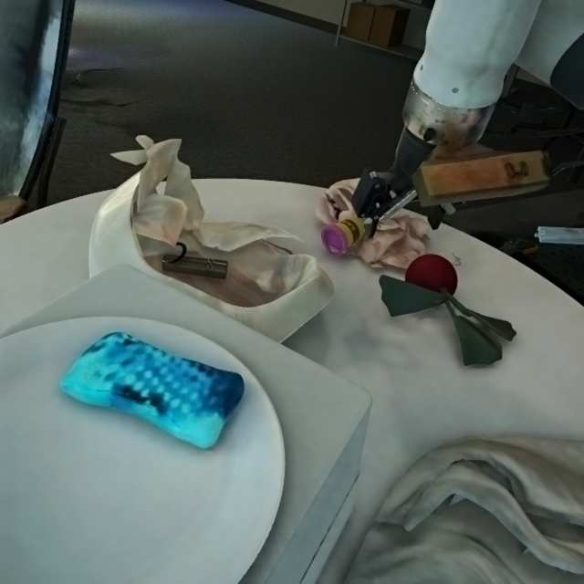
What's the camera depth reading for the red toy plant at (x=428, y=274)? Roughly is fine. ~0.72m.
what is distance of the yellow container at (x=354, y=225) to the camera
Roughly is fine. ~0.82m.
How far away does the point at (x=297, y=409) sit from the point where this was shot? Roughly is fine. ~0.37m.
From the camera, how far is the point at (x=397, y=483)? Roughly is fine. ~0.51m.
Which one's further back, the point at (x=116, y=367) or the point at (x=489, y=557)? The point at (x=489, y=557).
Tell me the distance from the viewpoint to the point at (x=450, y=4). Roughly is fine. ~0.44m.
